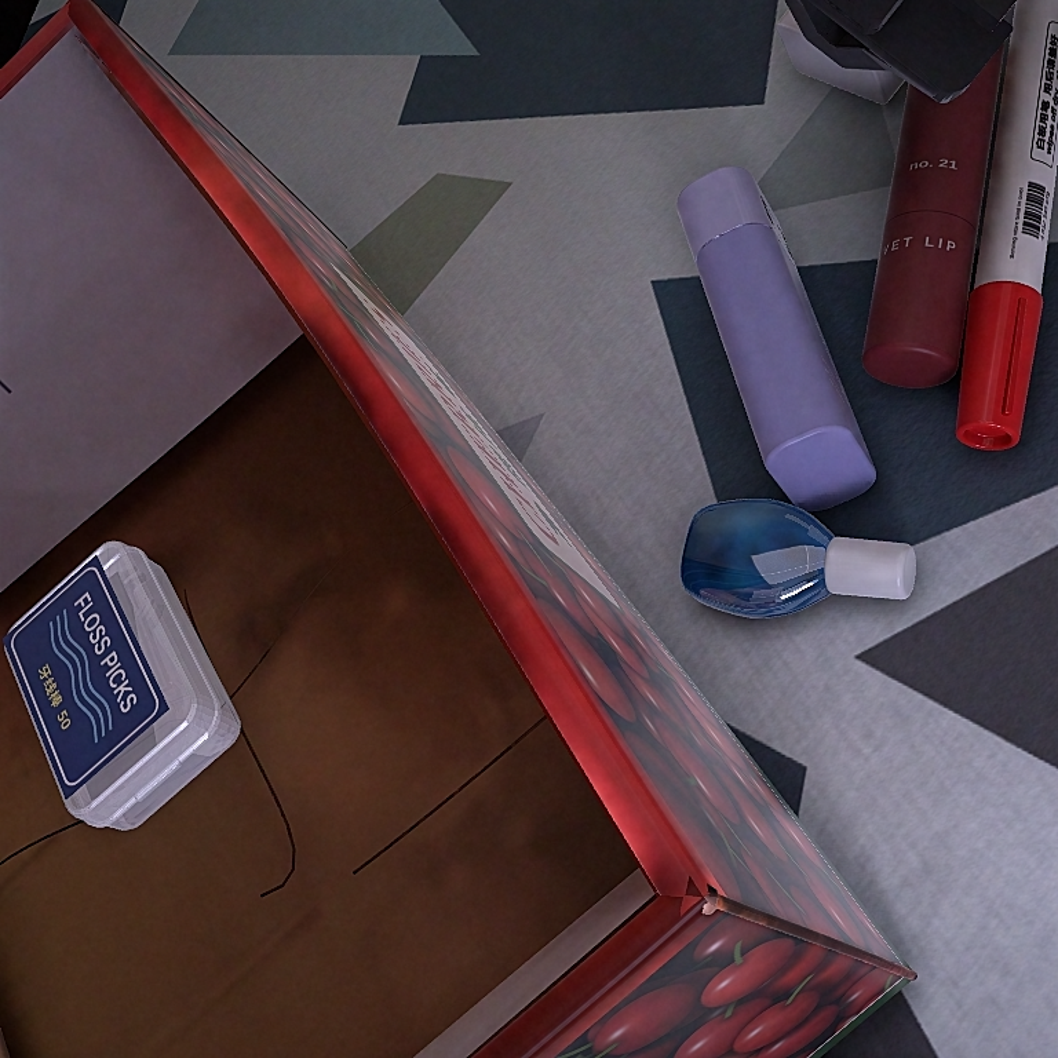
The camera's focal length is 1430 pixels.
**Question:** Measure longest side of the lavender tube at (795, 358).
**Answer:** I'd guess 3.5 in.

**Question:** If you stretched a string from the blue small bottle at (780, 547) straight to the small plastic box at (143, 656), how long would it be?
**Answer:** Around 7.1 in, point to point.

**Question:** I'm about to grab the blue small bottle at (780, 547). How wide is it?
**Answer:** It's about 1.4 in across.

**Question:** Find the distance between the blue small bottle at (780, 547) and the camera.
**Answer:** Its depth is about 13.1 in.

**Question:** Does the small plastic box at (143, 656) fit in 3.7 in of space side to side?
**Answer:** Yep

